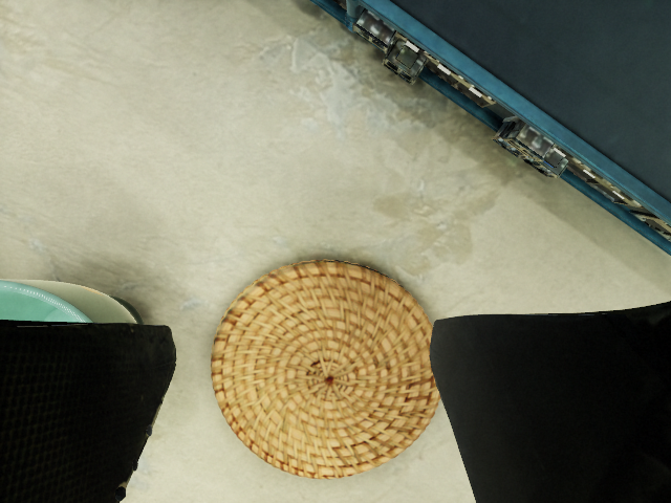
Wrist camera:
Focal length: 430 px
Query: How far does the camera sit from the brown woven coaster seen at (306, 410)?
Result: 0.203 m.
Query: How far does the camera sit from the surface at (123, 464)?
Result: 0.085 m.
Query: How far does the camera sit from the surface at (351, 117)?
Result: 0.185 m.
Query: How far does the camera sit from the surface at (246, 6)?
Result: 0.178 m.
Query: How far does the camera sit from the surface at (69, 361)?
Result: 0.069 m.
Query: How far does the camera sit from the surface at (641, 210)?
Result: 0.173 m.
